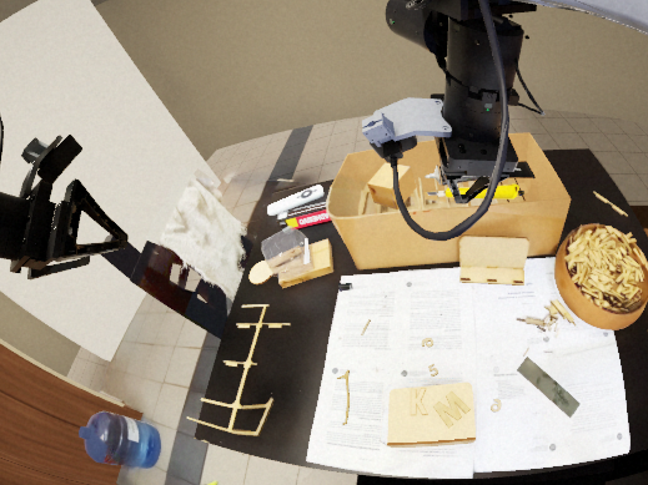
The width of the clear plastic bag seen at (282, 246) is 0.076 meters.
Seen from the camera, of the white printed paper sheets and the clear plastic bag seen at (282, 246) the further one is the clear plastic bag.
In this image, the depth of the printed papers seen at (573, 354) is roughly 0.284 meters.
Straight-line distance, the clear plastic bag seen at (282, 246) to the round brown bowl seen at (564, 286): 0.435 meters.
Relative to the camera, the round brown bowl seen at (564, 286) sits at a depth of 0.307 meters.
